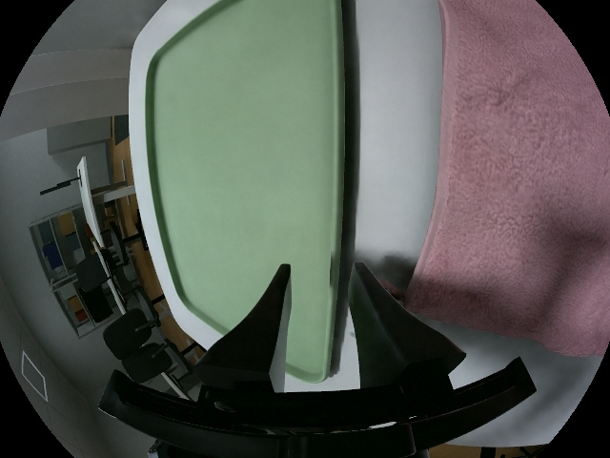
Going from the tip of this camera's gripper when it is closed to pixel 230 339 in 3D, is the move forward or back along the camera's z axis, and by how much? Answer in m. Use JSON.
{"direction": "back", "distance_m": 0.058}

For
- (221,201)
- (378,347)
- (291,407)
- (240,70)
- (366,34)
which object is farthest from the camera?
(221,201)

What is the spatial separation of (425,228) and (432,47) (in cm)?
10.2

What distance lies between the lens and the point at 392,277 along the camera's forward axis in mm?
133

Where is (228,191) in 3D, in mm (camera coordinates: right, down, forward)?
(-65, -32, 181)

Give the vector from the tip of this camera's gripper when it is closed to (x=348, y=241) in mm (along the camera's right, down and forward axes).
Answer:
(19, -16, 23)

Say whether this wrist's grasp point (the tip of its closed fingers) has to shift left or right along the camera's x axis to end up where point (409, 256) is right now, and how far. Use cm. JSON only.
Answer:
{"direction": "right", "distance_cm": 5.4}

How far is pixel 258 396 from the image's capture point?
44mm

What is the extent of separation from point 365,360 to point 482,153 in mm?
105

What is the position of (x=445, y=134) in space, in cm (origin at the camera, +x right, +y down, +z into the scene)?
(6.4, -4.3, 8.1)

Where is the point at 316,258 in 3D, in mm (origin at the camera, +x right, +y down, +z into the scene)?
(8, 20, 155)

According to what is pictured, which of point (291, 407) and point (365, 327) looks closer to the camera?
point (291, 407)

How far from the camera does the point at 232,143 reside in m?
0.163

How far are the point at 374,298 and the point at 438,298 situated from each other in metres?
0.050

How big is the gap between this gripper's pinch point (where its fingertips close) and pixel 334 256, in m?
0.018

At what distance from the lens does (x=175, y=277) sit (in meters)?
0.298

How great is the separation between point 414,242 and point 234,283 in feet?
0.581

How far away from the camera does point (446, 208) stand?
0.092 metres

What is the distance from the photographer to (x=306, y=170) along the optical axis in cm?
13.8

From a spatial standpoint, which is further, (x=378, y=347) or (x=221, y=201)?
(x=221, y=201)

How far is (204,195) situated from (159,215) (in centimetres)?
11.8

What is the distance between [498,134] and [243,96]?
0.163 meters

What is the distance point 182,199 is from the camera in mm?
228

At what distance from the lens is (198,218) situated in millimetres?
219

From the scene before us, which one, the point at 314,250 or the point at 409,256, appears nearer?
the point at 409,256

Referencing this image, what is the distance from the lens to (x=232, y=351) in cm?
5.5

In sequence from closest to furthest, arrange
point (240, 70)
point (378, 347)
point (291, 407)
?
point (291, 407) → point (378, 347) → point (240, 70)
